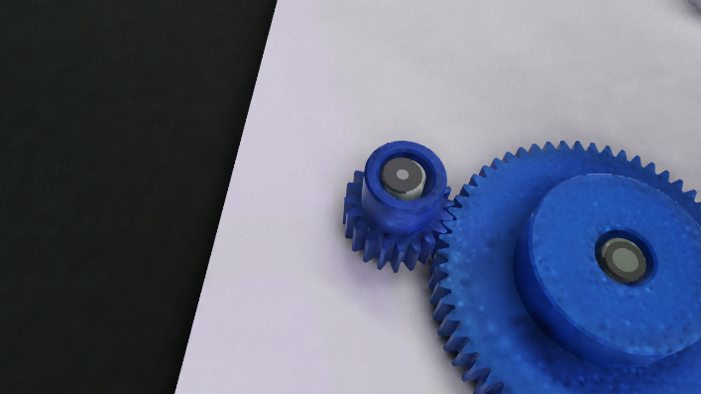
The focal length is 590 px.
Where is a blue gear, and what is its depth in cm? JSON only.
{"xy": [383, 229], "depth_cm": 11.2}
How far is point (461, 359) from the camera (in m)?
0.107
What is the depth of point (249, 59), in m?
0.154
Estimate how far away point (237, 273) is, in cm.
11.8
